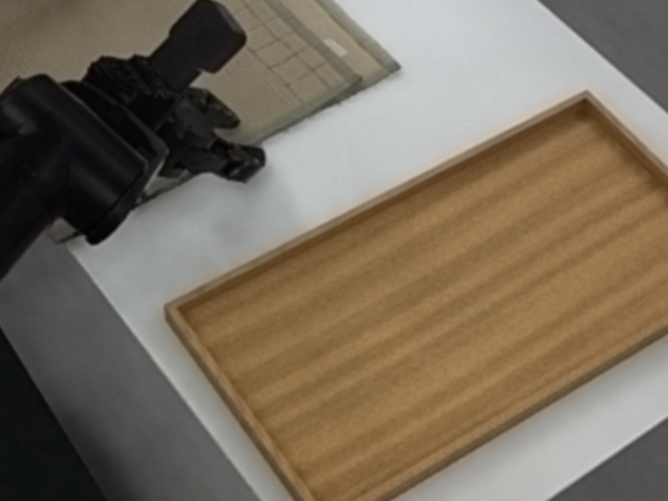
Query: Distance from the wooden tray seen at (558, 388) to the surface at (323, 403)?
1. 21 centimetres
2. 13 centimetres
Result: 1
Query: How do the surface at (461, 144) and the wooden tray seen at (558, 388) compare, which is closer to the camera?
1. the wooden tray seen at (558, 388)
2. the surface at (461, 144)
Result: 1
Query: How far away from the viewer does the surface at (323, 403) sit?
1. 111 centimetres
2. 464 centimetres
3. 227 centimetres
Result: 1
